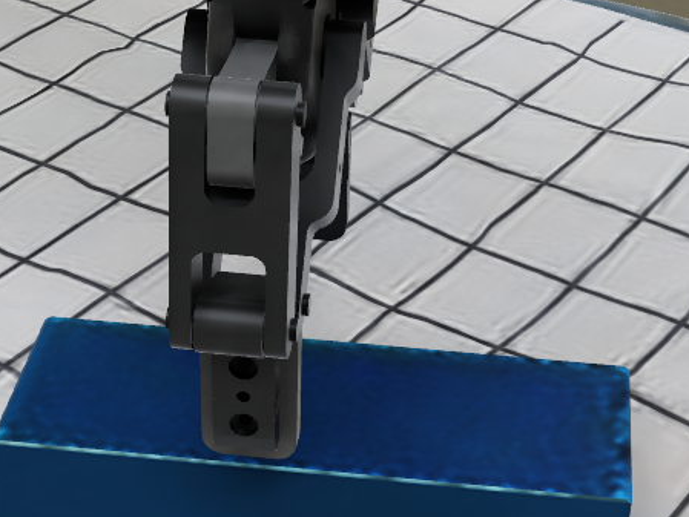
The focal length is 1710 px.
| measured depth of the dark blue box at <89, 424> | 431 millimetres |
| measured depth of pixel <293, 215> | 339 millimetres |
| spatial distance pixel <284, 115> to the dark blue box at <89, 424> | 138 millimetres |
| camera depth of pixel <416, 194> | 592 millimetres |
| pixel <39, 284> range from camera | 542 millimetres |
| closer: pixel <462, 187> or pixel <286, 77> | pixel <286, 77> |
| pixel <149, 316> camera range | 529 millimetres |
| spatial distance pixel <462, 187> to pixel <39, 284> | 152 millimetres |
